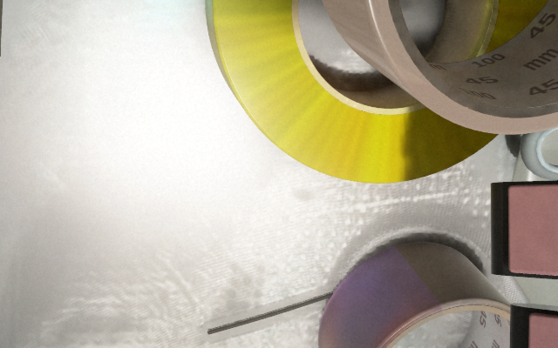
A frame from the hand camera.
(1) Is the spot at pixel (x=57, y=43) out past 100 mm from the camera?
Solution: Yep.
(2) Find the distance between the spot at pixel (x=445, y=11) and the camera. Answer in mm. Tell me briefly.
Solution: Roughly 264 mm.
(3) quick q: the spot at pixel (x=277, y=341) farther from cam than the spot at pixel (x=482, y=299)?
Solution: Yep.
